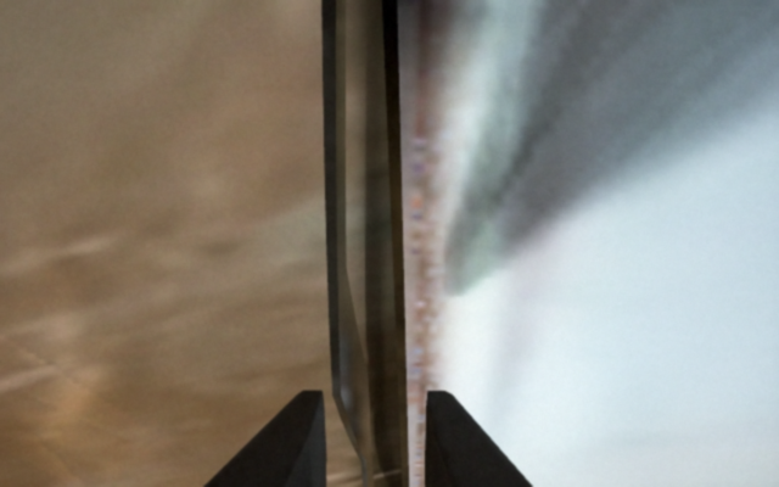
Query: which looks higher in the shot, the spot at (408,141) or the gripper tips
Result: the spot at (408,141)
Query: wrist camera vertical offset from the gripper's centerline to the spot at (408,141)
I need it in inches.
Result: up: 1.5 inches
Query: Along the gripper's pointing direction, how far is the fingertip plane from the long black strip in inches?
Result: roughly 0.7 inches
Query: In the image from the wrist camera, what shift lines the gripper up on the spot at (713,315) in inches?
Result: right: 2.0 inches / up: 0.2 inches
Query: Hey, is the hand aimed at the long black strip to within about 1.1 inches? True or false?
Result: true
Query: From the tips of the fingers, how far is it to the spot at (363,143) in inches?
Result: roughly 2.1 inches
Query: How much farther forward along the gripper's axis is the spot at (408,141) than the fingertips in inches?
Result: roughly 0.2 inches
